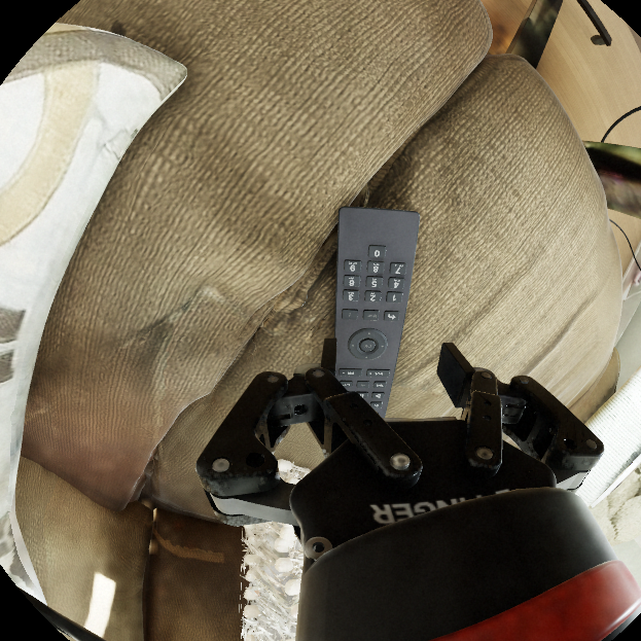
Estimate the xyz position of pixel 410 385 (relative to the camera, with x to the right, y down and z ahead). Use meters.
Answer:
(0.076, 0.056, 0.233)

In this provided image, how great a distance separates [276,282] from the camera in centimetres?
17.2

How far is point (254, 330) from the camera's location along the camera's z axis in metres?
0.20

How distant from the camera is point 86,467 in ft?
0.68

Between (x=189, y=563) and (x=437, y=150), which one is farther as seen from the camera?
(x=189, y=563)

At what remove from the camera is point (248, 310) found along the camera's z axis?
191mm

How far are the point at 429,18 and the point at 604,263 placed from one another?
288 mm

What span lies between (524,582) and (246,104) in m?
0.17

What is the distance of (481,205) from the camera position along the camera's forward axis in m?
0.16

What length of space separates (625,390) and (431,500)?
623 mm

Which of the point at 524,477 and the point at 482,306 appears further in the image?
the point at 482,306

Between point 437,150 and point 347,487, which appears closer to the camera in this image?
point 347,487

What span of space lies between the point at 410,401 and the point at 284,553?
17.9 cm

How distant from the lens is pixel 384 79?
113 mm

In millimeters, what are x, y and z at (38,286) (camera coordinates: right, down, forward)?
(-130, -16, 86)

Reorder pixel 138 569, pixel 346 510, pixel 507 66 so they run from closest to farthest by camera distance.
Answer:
1. pixel 346 510
2. pixel 507 66
3. pixel 138 569

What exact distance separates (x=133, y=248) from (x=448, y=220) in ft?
0.62

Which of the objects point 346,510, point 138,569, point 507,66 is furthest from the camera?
point 138,569

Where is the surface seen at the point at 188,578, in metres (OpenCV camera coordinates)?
(-0.164, 0.302, 0.216)

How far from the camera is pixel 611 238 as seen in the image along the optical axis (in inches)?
7.64

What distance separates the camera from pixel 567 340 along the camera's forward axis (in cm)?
23.4

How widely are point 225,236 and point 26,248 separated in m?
0.10

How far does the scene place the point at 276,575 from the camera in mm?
173
